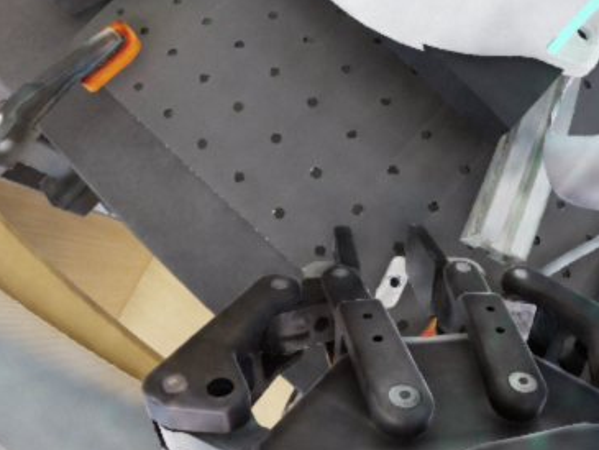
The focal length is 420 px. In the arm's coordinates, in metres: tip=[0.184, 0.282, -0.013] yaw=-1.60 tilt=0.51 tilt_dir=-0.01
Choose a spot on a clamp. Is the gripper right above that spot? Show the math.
Clamp: pixel (61, 188)
Where the gripper would land: (371, 248)
Offset right in the image ≈ -0.190 m
Offset up in the image ≈ 0.048 m
Image right, in the arm's axes = (cos(yaw), sin(yaw)) = (cos(-1.60), sin(-1.60)) = (-0.029, -1.000)
Image up, in the arm's axes = (-sin(yaw), cos(yaw)) = (1.000, -0.029)
Move = offset right × image right + offset up × image up = -0.190 × (-0.029, -1.000) + 0.048 × (1.000, -0.029) = (0.054, 0.189) m
Goal = tip + move = (0.184, 0.282) + (0.054, 0.189) = (0.238, 0.471) m
Length of the move = √(0.054² + 0.189²) = 0.197 m
Lined up (within 0.02 m)? 0.197 ≥ 0.02, so no
